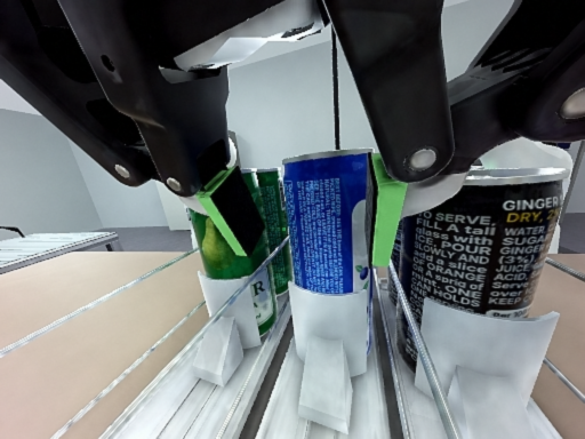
(1) Looking at this photo, what's the depth of the spot at (136, 428)?
Solution: 97 millimeters.
(2) Checking: how far is the spot at (152, 373) from my camera right now?
Solution: 135 millimeters.
(3) how far away is the spot at (234, 287) from the camera in this shot
Solution: 120 millimeters.
(4) What's the distance from my viewpoint to the spot at (487, 63)?
Solution: 36 millimeters.
(5) Looking at this photo, what's the depth of the spot at (322, 358)?
Solution: 100 millimeters.
(6) Checking: how far is the spot at (136, 428) from the spot at (234, 287)?
Solution: 87 millimeters.
(7) Compare the spot at (216, 199) with the spot at (195, 360): which one is closer to the camera?
Solution: The spot at (216, 199).
(8) What's the distance between the spot at (216, 199) and the spot at (487, 63)?
Solution: 77 millimeters.
